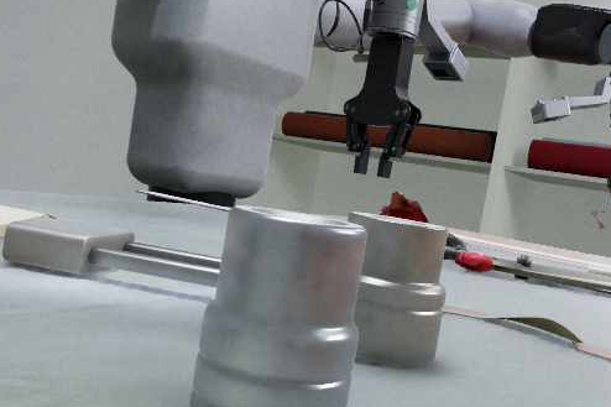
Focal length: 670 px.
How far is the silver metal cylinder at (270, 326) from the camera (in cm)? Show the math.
True size ≈ 3.4 cm
Edge pixels: (203, 315), (358, 341)
Size in the image = √((358 − 203)² + (341 − 315)²) = 157 px
Depth = focal length × true size / size in the image = 670 × 3.4 / 157 = 14.5 cm
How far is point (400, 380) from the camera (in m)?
0.20
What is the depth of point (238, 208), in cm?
14.2
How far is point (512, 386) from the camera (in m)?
0.21
